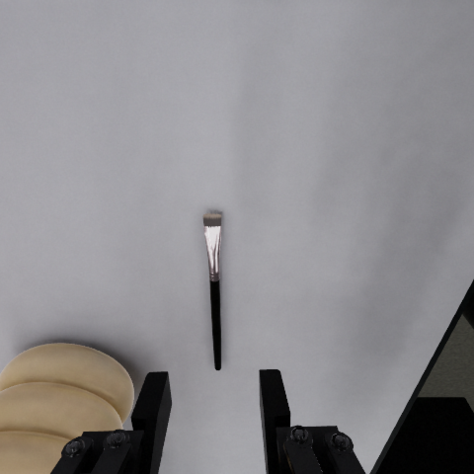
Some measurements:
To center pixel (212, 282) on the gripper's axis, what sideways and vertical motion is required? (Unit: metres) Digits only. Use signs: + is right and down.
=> -0.006, 0.011
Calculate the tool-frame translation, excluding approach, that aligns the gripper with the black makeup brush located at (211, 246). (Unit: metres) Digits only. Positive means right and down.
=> -0.006, -0.017
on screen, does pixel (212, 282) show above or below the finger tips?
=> above
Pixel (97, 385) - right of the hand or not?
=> no
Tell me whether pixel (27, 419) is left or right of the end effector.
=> left
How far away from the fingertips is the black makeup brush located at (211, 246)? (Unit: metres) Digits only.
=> 0.096
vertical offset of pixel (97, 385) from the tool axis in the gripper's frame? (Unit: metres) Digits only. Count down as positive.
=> 0.094
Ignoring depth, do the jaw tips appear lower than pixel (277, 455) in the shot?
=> no
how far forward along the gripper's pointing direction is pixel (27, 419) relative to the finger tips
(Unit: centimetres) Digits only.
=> 6.4
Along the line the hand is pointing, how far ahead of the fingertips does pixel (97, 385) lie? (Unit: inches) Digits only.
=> 3.9
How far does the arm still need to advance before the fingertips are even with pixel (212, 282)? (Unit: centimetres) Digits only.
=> 10.0
